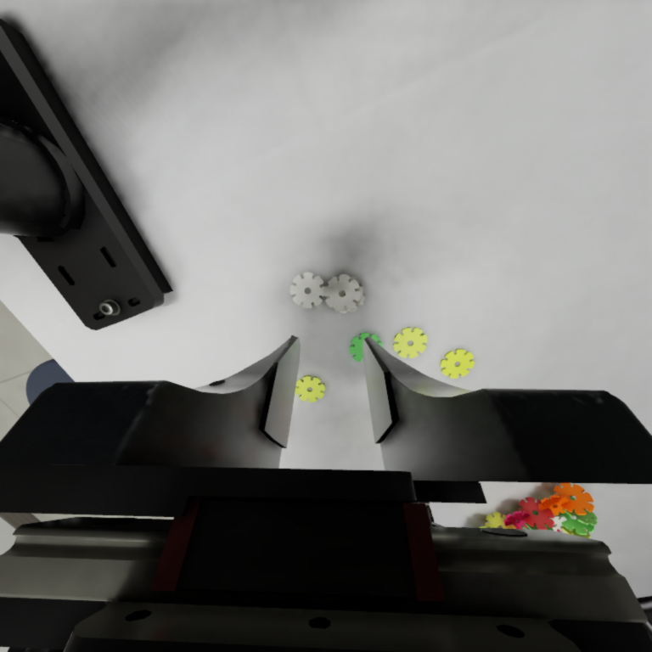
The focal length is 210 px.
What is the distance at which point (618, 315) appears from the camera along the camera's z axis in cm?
18.9

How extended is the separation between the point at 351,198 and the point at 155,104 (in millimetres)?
152

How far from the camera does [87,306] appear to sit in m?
0.17

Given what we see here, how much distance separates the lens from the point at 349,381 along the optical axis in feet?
0.71

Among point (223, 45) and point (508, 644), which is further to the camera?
point (223, 45)

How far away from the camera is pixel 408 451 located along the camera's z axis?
7.1 centimetres

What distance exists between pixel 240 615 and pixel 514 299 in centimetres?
24.7

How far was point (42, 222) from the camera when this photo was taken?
133 millimetres

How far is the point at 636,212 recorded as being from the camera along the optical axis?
16.3cm

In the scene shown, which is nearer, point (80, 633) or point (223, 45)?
point (80, 633)

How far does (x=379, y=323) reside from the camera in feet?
0.64

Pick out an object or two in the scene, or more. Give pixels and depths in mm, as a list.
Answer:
- yellow snowflake block (406, 331): 196 mm
- white snowflake block (316, 288): 185 mm
- yellow-green snowflake block (452, 360): 204 mm

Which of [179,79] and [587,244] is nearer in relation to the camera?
[179,79]

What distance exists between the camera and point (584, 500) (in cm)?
23.2

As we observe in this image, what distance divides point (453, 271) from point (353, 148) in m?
0.12

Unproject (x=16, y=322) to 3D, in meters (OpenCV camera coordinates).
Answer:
(-1.498, -0.018, 1.012)

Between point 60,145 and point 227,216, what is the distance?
101mm

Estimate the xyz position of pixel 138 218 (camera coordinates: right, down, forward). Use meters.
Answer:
(-0.154, -0.089, 0.172)
